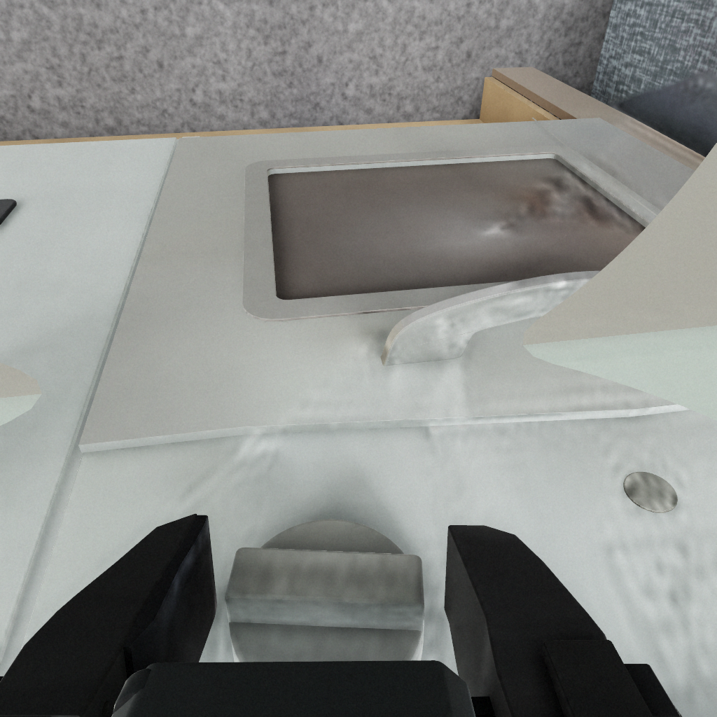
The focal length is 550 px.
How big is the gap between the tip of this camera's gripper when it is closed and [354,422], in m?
0.059

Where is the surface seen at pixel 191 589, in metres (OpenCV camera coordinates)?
(-0.030, 0.041, 0.098)

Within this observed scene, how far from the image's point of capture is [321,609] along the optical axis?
0.106 meters

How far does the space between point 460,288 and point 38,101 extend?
1.770ft

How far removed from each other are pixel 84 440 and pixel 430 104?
56.8 cm

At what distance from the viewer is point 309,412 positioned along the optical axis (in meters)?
0.172

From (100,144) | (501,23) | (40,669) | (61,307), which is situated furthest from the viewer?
(501,23)

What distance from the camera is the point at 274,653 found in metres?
0.106

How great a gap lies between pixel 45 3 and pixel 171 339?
0.492 metres

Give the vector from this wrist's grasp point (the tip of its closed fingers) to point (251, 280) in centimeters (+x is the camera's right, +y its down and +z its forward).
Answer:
(-4.0, -7.6, 11.9)

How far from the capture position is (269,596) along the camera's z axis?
0.342ft

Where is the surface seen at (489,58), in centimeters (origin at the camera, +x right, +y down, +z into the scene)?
(14.1, -32.4, 59.3)

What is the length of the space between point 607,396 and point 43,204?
0.307m

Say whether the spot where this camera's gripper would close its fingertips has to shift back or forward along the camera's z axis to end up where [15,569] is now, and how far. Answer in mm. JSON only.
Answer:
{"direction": "forward", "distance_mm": 20}

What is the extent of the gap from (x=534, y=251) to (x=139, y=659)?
238 millimetres

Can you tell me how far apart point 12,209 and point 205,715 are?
33.5 centimetres

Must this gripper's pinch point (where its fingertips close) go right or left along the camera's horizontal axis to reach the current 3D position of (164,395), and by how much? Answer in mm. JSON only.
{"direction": "left", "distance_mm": 58}

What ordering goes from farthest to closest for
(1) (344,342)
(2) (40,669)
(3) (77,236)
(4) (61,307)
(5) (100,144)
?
(5) (100,144)
(3) (77,236)
(4) (61,307)
(1) (344,342)
(2) (40,669)

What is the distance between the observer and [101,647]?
0.244 feet

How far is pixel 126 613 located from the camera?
0.264 ft

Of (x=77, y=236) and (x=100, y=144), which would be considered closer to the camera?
(x=77, y=236)

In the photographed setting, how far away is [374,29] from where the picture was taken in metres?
0.559

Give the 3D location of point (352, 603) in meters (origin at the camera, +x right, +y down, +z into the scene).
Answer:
(-0.001, 0.046, 0.104)

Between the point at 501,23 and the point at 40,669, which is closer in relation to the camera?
the point at 40,669

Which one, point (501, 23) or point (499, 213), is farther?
point (501, 23)

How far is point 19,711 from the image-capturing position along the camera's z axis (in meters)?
0.065

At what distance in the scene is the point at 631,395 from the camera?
7.00 inches
